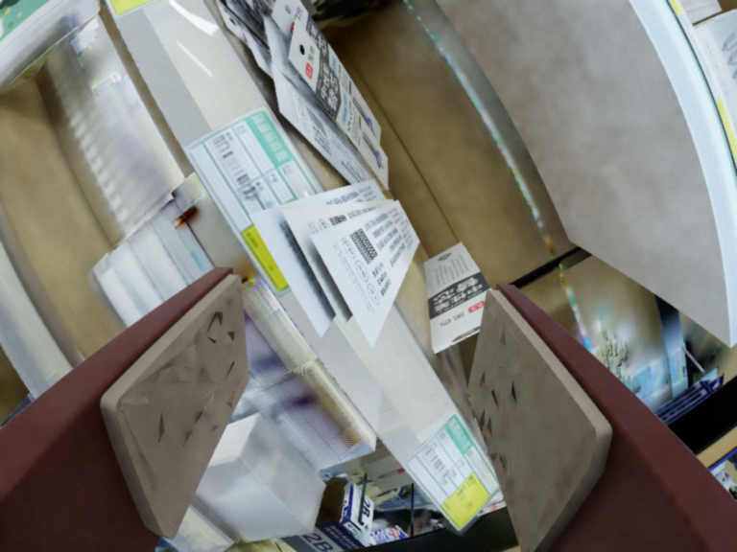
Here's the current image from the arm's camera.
Question: Estimate depth: the spot at pixel (284, 240). Report lengths in cm. Number only.
Answer: 9.8

Question: From where the camera stands, is the spot at pixel (580, 488) or the white box at (276, 476) closer?
Answer: spot at pixel (580, 488)

Question: Quick one: depth of the spot at pixel (366, 294), in cm? Number only.
Answer: 11.8

Question: Which has the larger distance to the camera, the spot at pixel (229, 387) or the spot at pixel (39, 303)?
Answer: spot at pixel (39, 303)

Question: Depth estimate for the spot at pixel (271, 26), please. Report lengths in cm. Number only.
Answer: 16.3

